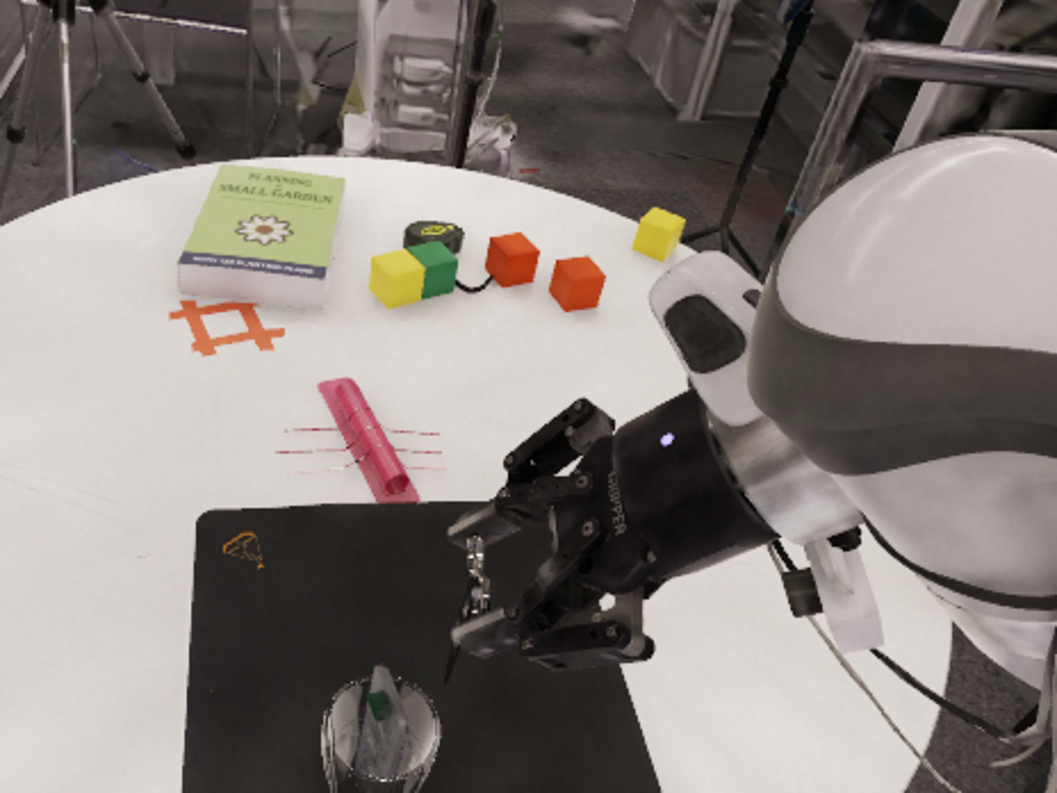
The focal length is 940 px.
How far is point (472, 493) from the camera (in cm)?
96.1
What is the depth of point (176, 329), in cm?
110.4
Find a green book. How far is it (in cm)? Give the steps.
Pixel: (272, 263)
Opposite edges: (193, 227), (336, 244)
Size in the image = √((336 - 193)² + (244 - 227)²) = 144 px
Real size ≈ 18.2 cm
Distance = focal length × real size / size in the image = 940 × 18.2 / 144 = 118.8 cm
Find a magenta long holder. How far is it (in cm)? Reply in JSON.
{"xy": [374, 466], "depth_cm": 94.9}
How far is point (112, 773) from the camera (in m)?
0.708
